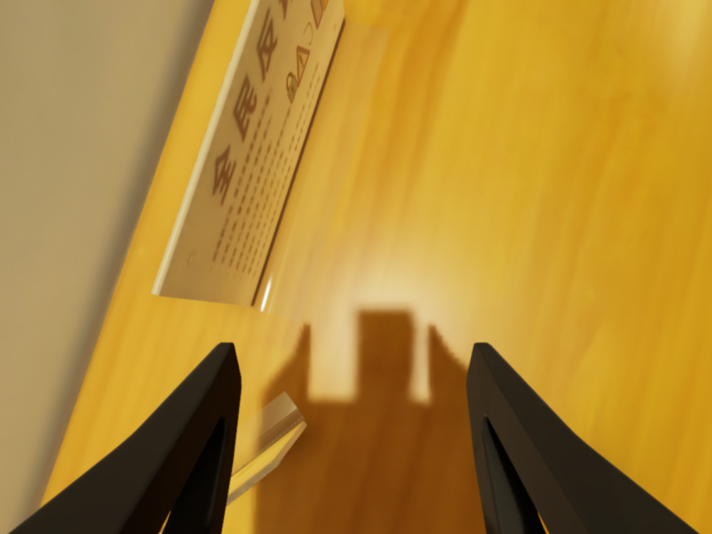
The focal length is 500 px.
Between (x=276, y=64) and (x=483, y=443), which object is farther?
(x=276, y=64)

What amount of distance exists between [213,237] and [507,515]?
4.73 inches

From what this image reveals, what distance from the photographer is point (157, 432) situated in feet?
0.250

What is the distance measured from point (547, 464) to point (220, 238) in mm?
133

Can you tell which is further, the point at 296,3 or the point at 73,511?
the point at 296,3

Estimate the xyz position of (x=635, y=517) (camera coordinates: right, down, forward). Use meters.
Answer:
(0.033, 0.030, 0.061)

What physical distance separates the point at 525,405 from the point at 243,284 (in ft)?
0.506

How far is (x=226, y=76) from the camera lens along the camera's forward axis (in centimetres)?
14.6

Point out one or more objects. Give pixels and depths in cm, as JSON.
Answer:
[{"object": "acrylic sign", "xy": [298, 159], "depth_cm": 24.3}]

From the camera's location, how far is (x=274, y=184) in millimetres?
217

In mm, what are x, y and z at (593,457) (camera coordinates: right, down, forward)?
(33, 27, 71)

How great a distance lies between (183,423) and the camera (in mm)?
78

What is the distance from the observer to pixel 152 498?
0.067 meters

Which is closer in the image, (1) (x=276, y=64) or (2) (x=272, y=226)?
(1) (x=276, y=64)

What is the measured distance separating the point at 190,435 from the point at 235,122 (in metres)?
0.106

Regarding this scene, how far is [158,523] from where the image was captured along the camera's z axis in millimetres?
70

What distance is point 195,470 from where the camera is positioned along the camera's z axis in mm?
97

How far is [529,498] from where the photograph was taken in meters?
0.095
